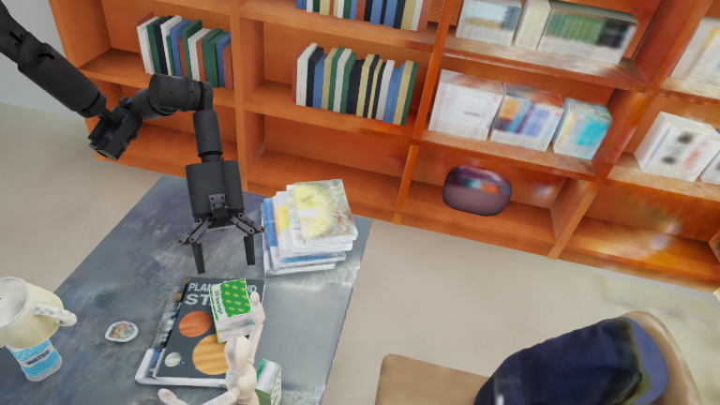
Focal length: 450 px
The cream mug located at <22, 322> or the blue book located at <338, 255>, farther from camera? The blue book
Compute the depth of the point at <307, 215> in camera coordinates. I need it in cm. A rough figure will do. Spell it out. One hundred eight centimetres
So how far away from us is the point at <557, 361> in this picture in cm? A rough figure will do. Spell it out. Ninety-eight centimetres
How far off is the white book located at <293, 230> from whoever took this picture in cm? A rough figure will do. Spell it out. One hundred six centimetres
